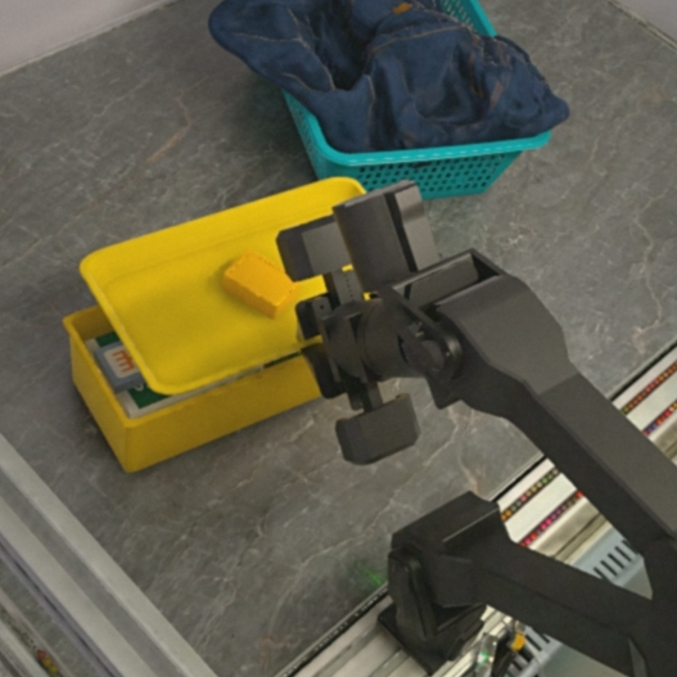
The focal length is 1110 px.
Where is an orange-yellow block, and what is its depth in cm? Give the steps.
Pixel: (251, 278)
Endpoints: (231, 265), (291, 302)
Size in pixels = sqrt((291 - 231)^2 + (302 - 265)^2) = 70 px
Actual size ≈ 5.9 cm
Distance = focal length * actual size / size in pixels = 1110 * 5.9 / 70 = 93.6 cm
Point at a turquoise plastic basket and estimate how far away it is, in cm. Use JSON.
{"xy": [332, 165], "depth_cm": 110.6}
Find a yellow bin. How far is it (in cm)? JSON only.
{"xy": [186, 418], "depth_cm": 93.0}
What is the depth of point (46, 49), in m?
1.263
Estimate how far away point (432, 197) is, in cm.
120.8
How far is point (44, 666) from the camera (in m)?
0.872
